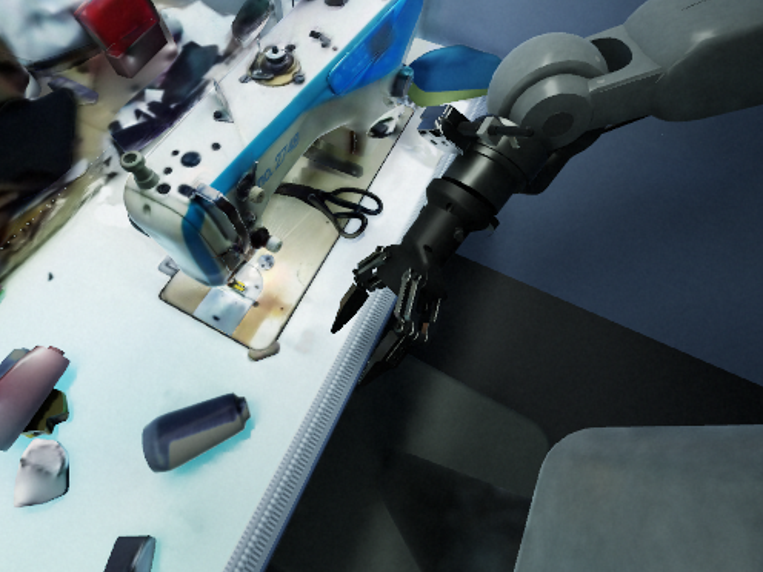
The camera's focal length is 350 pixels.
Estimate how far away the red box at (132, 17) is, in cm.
73.1
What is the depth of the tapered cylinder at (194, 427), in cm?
38.5
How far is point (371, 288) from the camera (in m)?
0.395
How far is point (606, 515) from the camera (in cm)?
13.4
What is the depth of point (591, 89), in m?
0.269
